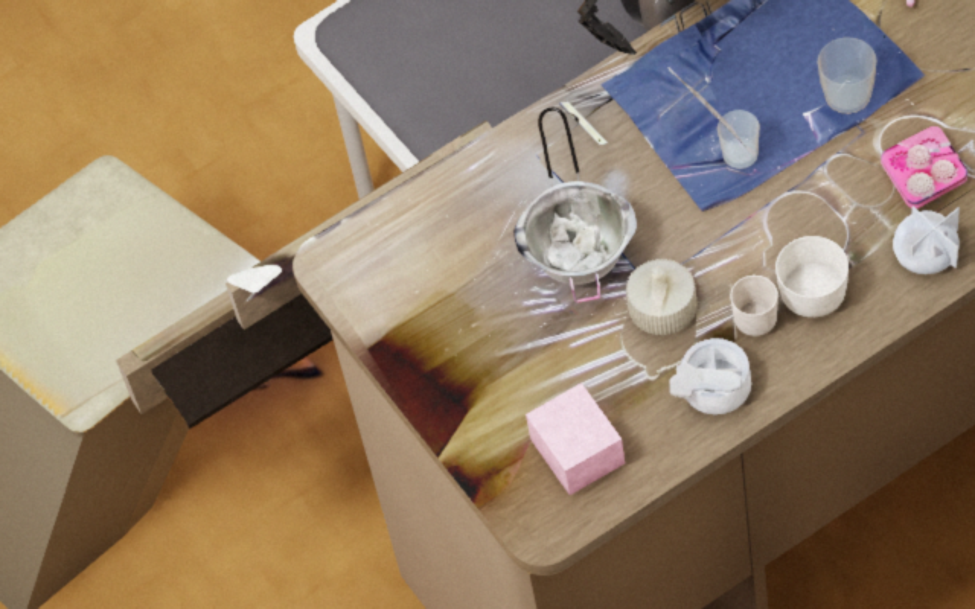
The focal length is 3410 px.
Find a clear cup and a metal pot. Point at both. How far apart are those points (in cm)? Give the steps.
Clear cup: at (850, 57), depth ≈ 422.0 cm
Metal pot: at (599, 201), depth ≈ 415.1 cm
Offset in the image plane ≈ 36.2 cm
Depth offset = 422.0 - 415.1 = 6.9 cm
Straight-line distance = √(offset in the image plane² + depth offset²) = √(36.2² + 6.9²) = 36.9 cm
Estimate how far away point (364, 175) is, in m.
5.012
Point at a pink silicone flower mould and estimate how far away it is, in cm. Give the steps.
Pixel: (899, 171)
Opposite edges: (892, 184), (954, 150)
Apparent size = √((954 - 892)² + (184 - 150)²) = 71 px
Actual size ≈ 8.9 cm
Distance from the camera = focal length × actual size / apparent size = 3410 × 8.9 / 71 = 427.5 cm
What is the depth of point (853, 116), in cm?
422.3
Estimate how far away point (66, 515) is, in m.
4.626
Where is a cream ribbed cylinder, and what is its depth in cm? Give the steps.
Pixel: (661, 297)
Opposite edges: (658, 259), (664, 334)
Apparent size = √((664 - 658)² + (334 - 259)²) = 75 px
Actual size ≈ 9.1 cm
Distance from the camera = focal length × actual size / apparent size = 3410 × 9.1 / 75 = 413.7 cm
